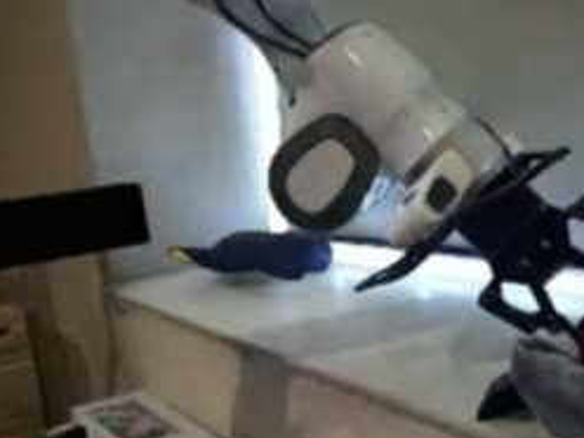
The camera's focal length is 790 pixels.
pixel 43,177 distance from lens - 1.71 meters
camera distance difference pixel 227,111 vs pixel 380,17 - 0.25 meters
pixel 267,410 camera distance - 1.01 meters
